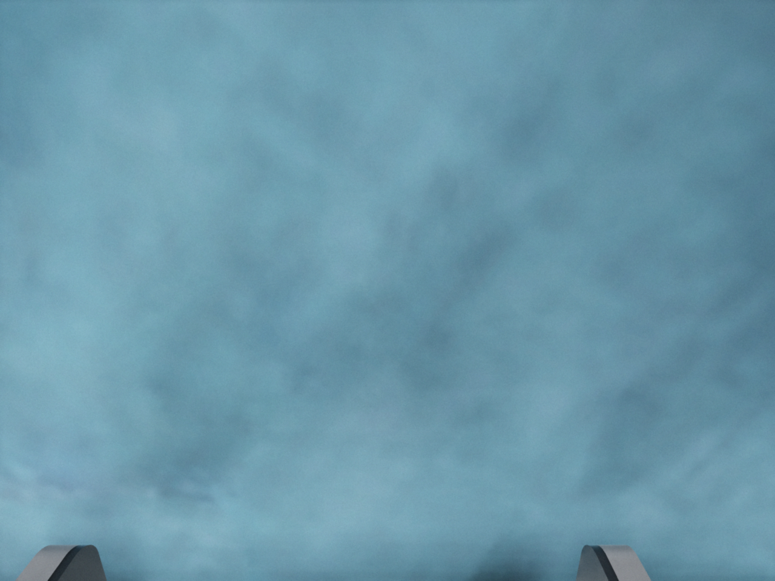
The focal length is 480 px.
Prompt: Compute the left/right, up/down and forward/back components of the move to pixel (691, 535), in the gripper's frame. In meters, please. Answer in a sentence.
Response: Move 0.079 meters to the right, 0.014 meters down and 0.016 meters forward.

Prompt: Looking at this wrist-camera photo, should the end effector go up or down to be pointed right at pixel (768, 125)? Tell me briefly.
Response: The answer is up.

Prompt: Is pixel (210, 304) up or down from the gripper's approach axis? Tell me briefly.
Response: It's up.

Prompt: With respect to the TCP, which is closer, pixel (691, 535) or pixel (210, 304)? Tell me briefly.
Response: It's pixel (210, 304) that's closer.

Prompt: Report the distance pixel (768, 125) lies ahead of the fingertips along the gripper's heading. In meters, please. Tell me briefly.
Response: Still 0.017 meters.

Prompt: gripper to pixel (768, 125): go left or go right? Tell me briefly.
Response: Pixel (768, 125)? right.

